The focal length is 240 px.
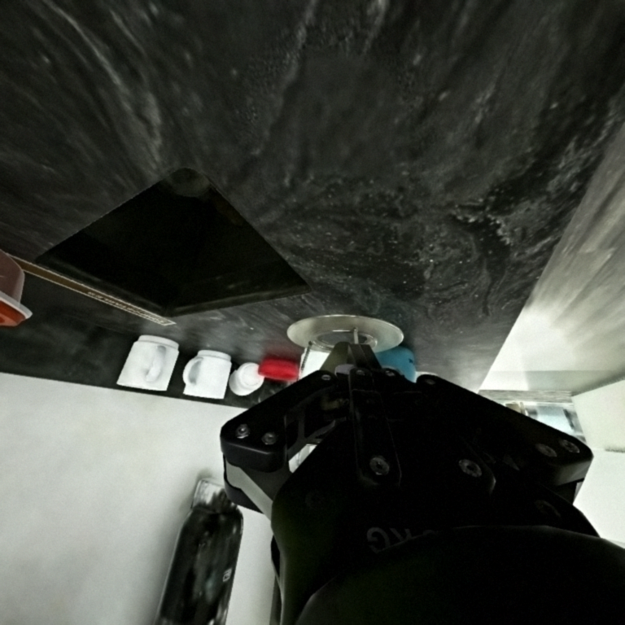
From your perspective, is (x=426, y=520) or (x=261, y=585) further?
(x=261, y=585)

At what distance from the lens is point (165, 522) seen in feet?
1.641

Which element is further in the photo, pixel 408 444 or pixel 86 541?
pixel 86 541

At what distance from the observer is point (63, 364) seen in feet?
1.237

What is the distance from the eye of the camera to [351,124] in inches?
4.14

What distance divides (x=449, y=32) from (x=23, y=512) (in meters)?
0.645

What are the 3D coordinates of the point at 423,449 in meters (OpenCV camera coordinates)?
(0.037, 0.046, 0.080)

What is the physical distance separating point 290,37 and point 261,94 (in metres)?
0.021

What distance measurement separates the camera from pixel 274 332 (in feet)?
1.193

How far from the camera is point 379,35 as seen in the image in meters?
0.081

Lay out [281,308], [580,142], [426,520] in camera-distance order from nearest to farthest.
[426,520]
[580,142]
[281,308]

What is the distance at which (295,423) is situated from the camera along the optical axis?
102 mm

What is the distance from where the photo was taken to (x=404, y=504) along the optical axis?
62mm

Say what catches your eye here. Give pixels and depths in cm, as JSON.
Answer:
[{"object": "white mug", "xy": [157, 366], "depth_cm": 40.0}, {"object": "white cylindrical container", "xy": [242, 384], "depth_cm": 53.4}]

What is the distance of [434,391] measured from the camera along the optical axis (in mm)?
110

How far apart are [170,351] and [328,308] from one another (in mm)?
343

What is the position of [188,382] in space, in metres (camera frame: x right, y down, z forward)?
(-0.234, 0.133, 0.451)

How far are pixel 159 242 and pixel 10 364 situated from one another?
0.904 feet
